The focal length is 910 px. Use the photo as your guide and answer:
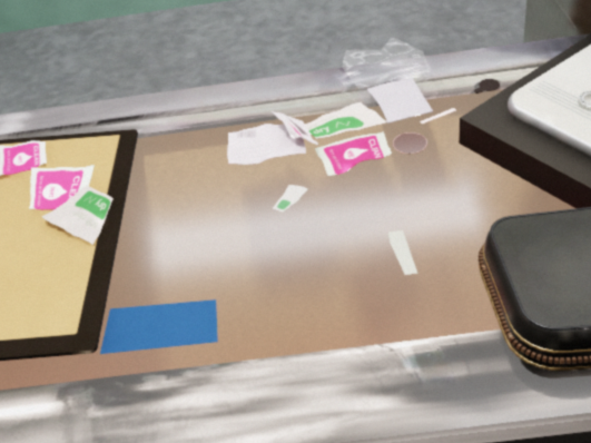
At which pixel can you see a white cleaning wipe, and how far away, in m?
(399, 95), 0.558 m

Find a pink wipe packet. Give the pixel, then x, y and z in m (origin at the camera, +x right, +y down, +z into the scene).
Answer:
[376,148], at (0.046, -0.042, 0.525)

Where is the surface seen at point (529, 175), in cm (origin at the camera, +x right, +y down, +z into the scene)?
(12.3, -2.4, 48.8)

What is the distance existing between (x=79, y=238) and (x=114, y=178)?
0.166ft

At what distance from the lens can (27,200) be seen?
518 millimetres

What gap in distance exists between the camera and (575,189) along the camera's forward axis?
466 mm

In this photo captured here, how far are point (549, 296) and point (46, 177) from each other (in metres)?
0.298

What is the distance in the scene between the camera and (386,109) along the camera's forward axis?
54.7cm

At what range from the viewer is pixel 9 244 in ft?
1.614

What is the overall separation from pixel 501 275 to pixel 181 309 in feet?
0.508

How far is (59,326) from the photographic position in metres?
0.444

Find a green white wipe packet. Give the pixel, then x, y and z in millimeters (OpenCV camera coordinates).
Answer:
[351,119], at (33, -61, 543)

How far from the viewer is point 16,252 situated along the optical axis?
0.487 meters

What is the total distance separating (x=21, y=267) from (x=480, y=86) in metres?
0.290

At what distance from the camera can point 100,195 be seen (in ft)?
1.674

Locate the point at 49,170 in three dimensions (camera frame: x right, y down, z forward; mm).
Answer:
(-146, -30, 535)

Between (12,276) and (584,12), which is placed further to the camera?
(584,12)

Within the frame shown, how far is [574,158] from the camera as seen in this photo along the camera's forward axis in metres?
0.474

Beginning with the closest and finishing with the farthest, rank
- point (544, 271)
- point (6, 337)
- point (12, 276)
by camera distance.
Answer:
point (544, 271) → point (6, 337) → point (12, 276)

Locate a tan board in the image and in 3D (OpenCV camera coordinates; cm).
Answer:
(17, 281), at (-14.5, 3.1, 47.0)

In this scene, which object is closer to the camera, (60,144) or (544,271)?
(544,271)
